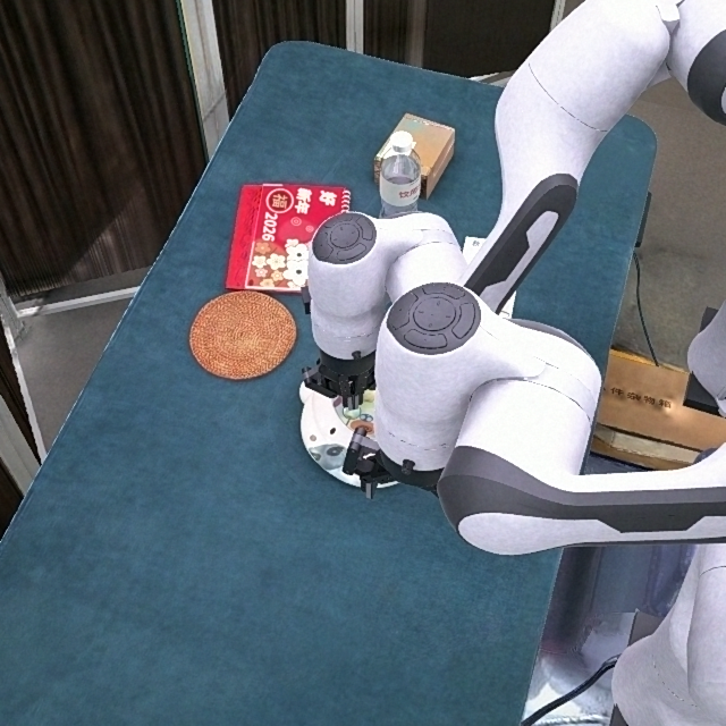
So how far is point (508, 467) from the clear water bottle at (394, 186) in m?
0.84 m
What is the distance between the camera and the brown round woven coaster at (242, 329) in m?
1.55 m
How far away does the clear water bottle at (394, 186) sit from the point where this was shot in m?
1.51 m
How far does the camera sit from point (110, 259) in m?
2.31 m
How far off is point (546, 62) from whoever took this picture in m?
1.00 m
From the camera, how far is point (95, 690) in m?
1.27 m
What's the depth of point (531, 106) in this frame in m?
1.02 m
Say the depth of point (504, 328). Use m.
0.79 m
